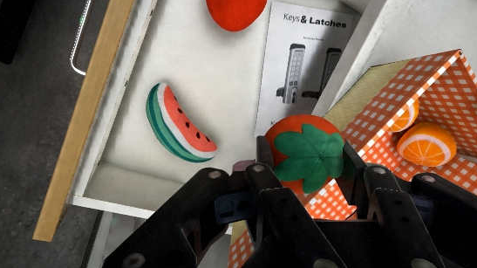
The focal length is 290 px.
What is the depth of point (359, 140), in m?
0.23
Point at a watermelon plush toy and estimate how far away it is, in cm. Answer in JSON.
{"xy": [194, 149], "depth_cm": 39.9}
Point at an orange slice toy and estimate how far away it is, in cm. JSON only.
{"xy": [421, 147], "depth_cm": 30.6}
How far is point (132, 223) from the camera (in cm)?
51.3
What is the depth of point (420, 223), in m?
0.09
